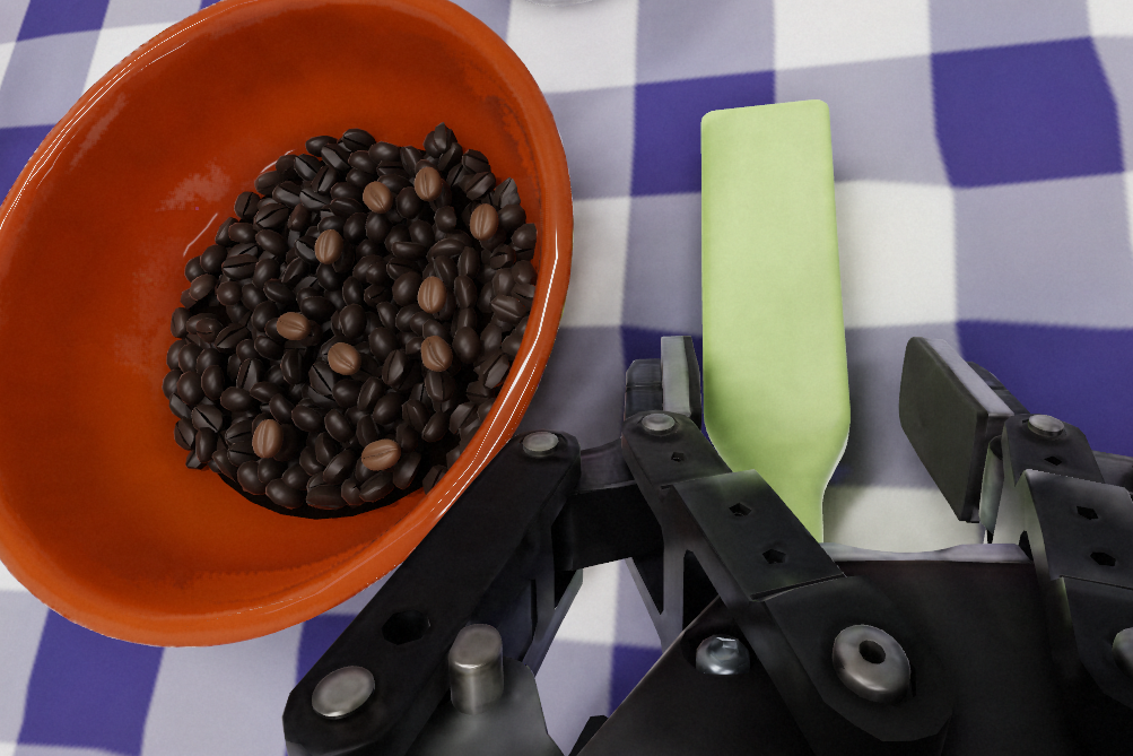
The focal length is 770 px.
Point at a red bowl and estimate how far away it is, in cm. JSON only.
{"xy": [139, 133], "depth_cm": 21.8}
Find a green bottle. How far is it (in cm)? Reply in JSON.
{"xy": [751, 345], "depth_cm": 17.1}
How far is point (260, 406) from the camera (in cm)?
21.6
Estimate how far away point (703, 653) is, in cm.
8.2
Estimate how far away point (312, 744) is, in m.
0.07
